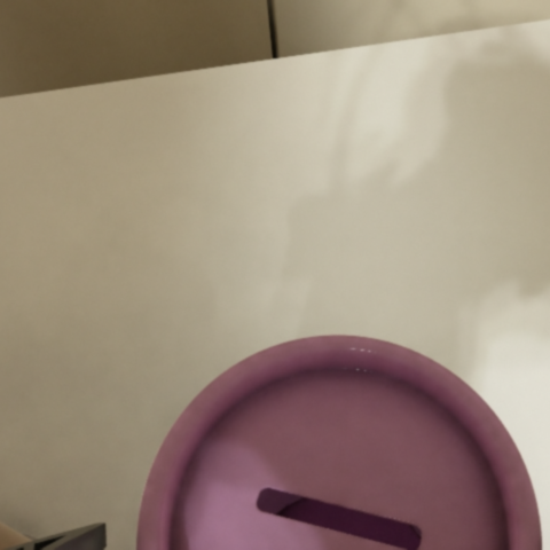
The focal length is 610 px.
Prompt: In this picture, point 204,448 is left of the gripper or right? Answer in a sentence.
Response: From the hand's current position, point 204,448 is to the left.

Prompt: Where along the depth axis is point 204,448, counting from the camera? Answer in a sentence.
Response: In camera coordinates, point 204,448 has a depth of 12.5 centimeters.

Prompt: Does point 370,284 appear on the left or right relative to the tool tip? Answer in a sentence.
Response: Relative to the gripper, point 370,284 is on the right.

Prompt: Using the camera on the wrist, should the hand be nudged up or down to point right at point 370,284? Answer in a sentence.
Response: Judging by the wrist camera, the tool tip reaches alignment with point 370,284 by moving up.

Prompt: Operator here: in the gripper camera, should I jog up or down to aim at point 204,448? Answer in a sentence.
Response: Per the wrist feed, pointing the jaws at point 204,448 needs a move up.

